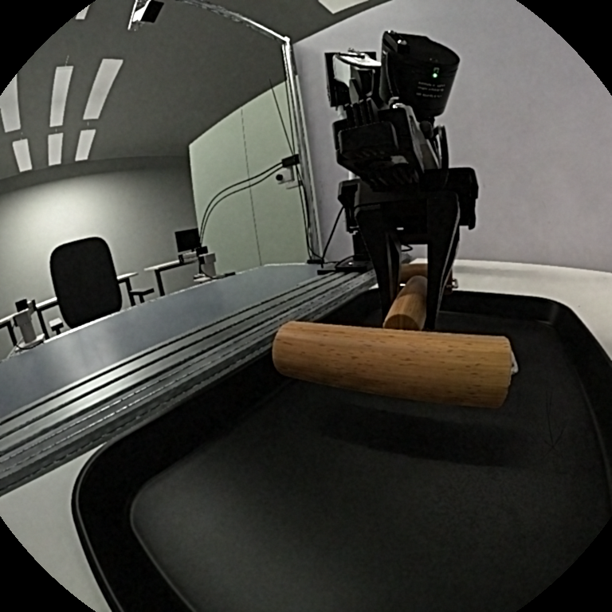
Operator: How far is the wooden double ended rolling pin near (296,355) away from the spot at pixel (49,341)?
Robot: 71.2 cm
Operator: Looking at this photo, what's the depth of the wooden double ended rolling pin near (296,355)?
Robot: 11.4 cm
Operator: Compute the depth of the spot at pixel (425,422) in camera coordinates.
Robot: 11.8 cm
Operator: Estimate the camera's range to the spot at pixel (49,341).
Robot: 41.0 cm
